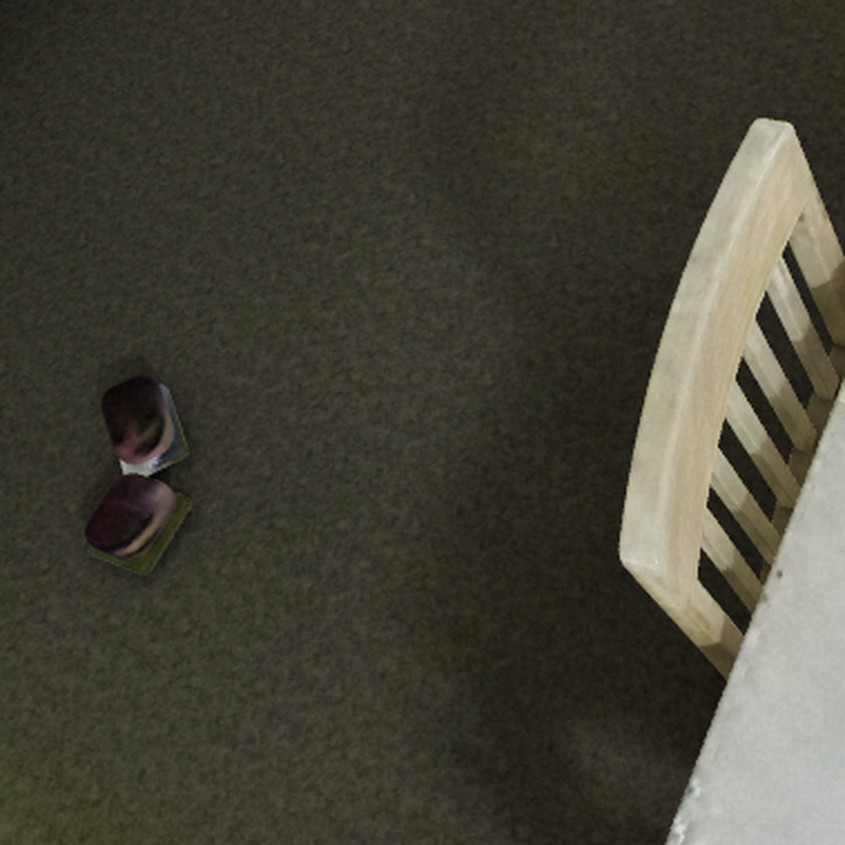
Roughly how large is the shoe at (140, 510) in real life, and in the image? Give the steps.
True size ≈ 13.8 cm
Opposite edges: (110, 561), (158, 482)
Apparent size = √((158 − 110)² + (561 − 482)²) = 92 px
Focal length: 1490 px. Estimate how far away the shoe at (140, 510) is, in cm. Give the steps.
Depth = focal length × true size / apparent size = 1490 × 13.8 / 92 = 223.5 cm
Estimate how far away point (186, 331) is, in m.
2.318
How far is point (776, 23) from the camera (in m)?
2.401
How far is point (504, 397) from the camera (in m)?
2.163
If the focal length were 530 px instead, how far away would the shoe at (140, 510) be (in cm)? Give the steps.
Depth = focal length × true size / apparent size = 530 × 13.8 / 92 = 79.5 cm
